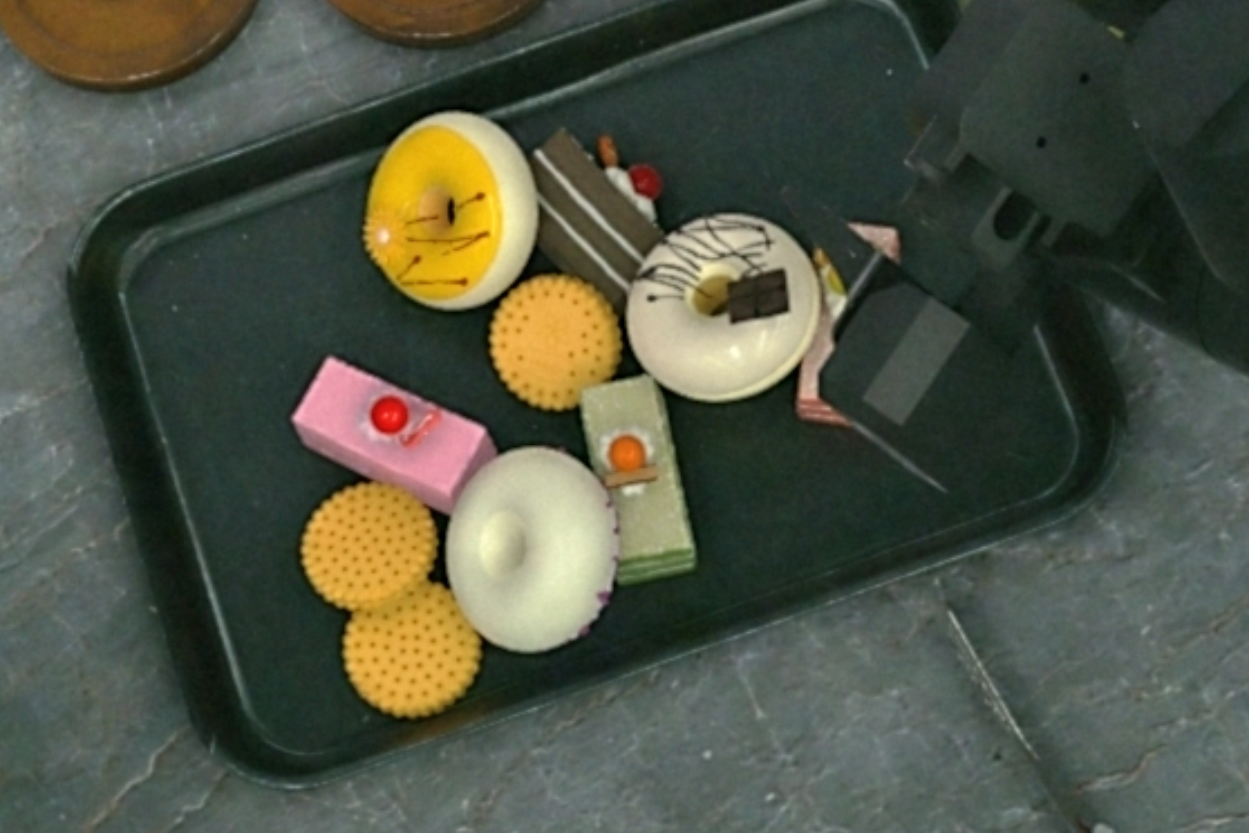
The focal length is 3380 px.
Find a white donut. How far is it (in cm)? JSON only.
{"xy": [735, 269], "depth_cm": 118.6}
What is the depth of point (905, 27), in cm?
126.1
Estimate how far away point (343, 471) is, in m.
1.225
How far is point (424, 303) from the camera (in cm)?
124.5
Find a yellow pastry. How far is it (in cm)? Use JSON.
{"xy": [471, 162], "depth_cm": 120.7}
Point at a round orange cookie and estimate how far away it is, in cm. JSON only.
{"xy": [401, 648], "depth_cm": 118.9}
